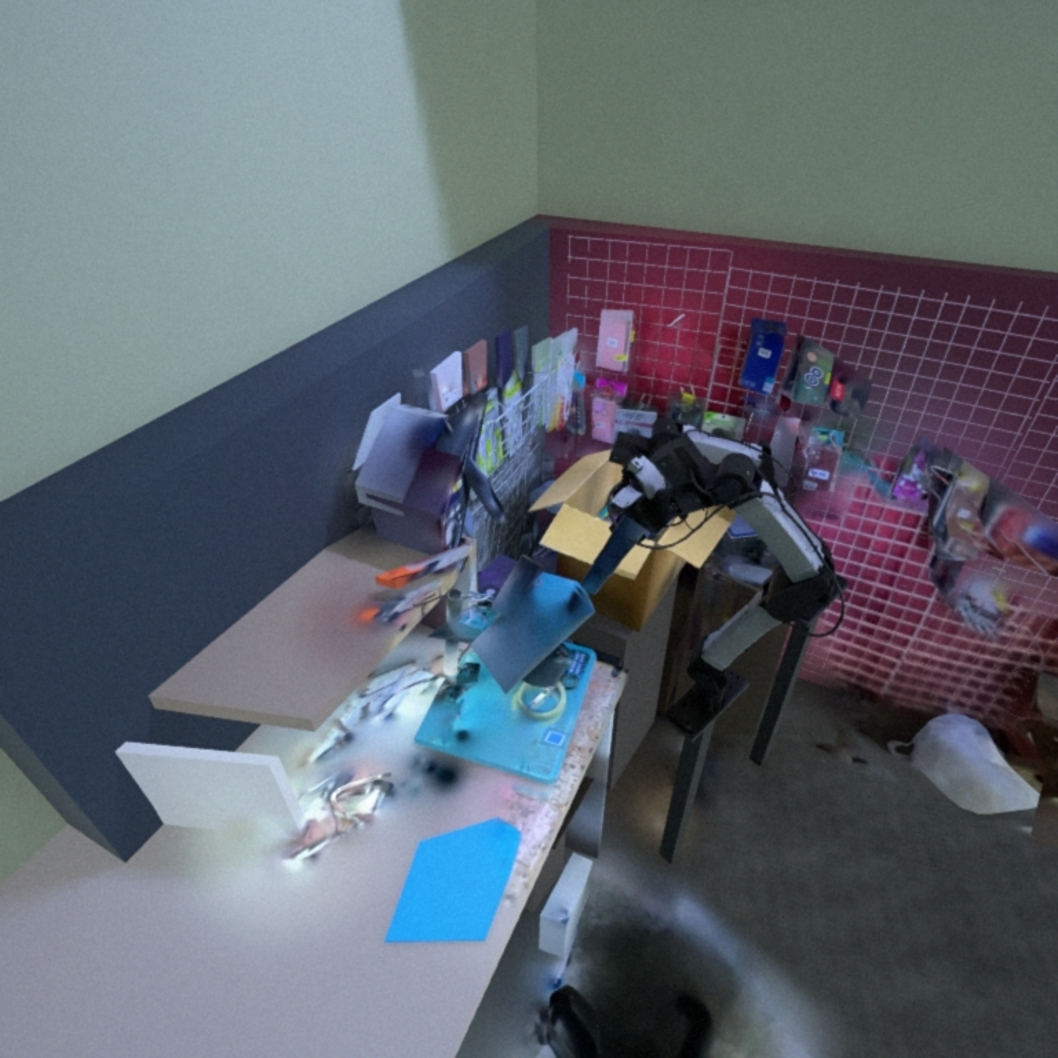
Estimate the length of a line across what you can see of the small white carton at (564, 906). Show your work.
Real size ≈ 24.7 cm
Edges: (546, 951), (584, 857)
Apparent size = √((584 - 546)² + (951 - 857)²) = 101 px
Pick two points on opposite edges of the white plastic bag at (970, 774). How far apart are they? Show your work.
Real size ≈ 21.1 cm
Edges: (948, 796), (997, 750)
Apparent size = √((997 - 948)² + (796 - 750)²) = 67 px
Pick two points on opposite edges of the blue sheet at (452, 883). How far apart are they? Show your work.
Real size ≈ 14.9 cm
Edges: (410, 868), (499, 900)
Apparent size = √((499 - 410)² + (900 - 868)²) = 95 px
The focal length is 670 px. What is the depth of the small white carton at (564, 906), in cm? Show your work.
Distance = focal length × real size / apparent size = 670 × 24.7 / 101 = 163.9 cm
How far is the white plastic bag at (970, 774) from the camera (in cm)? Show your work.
Distance = focal length × real size / apparent size = 670 × 21.1 / 67 = 211.0 cm
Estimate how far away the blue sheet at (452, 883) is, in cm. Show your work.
Distance = focal length × real size / apparent size = 670 × 14.9 / 95 = 105.1 cm
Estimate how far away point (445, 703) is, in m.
1.294
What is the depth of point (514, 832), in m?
1.108
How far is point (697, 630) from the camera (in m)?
2.033
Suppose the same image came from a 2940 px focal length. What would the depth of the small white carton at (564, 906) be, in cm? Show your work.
Distance = focal length × real size / apparent size = 2940 × 24.7 / 101 = 719.0 cm
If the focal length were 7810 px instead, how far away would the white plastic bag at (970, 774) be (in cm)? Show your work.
Distance = focal length × real size / apparent size = 7810 × 21.1 / 67 = 2459.6 cm
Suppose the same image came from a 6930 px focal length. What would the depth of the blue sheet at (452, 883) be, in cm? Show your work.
Distance = focal length × real size / apparent size = 6930 × 14.9 / 95 = 1086.9 cm
